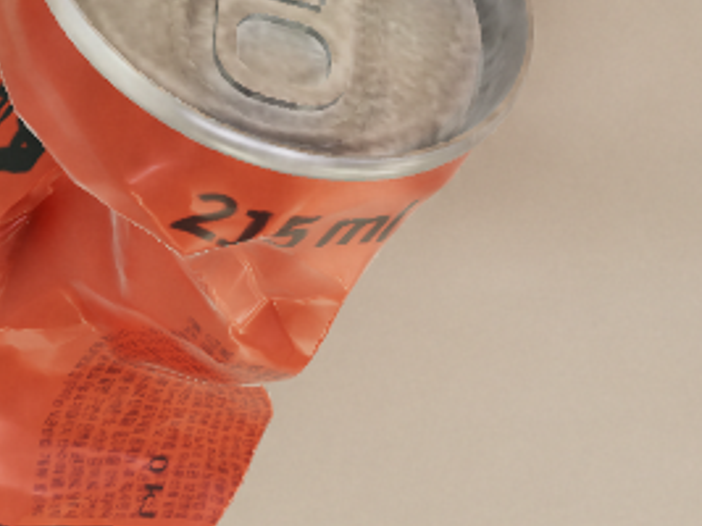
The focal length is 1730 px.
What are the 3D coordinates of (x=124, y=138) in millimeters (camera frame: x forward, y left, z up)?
(153, 20, 11)

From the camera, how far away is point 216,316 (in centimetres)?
18.0

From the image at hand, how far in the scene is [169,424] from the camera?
0.720ft

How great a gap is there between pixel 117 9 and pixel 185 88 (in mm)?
10

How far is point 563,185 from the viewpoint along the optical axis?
0.232 meters

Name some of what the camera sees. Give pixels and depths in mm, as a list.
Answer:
- crushed red can (14, 395): 211 mm

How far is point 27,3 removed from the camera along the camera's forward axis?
0.515ft

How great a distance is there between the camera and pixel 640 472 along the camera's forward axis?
28.9cm

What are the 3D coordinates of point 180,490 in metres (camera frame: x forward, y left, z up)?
(0.226, 0.022, -0.029)

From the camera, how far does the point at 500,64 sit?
0.174 meters

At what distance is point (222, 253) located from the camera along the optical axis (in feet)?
0.550

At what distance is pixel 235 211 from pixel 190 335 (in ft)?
0.105

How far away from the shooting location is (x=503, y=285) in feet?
0.821
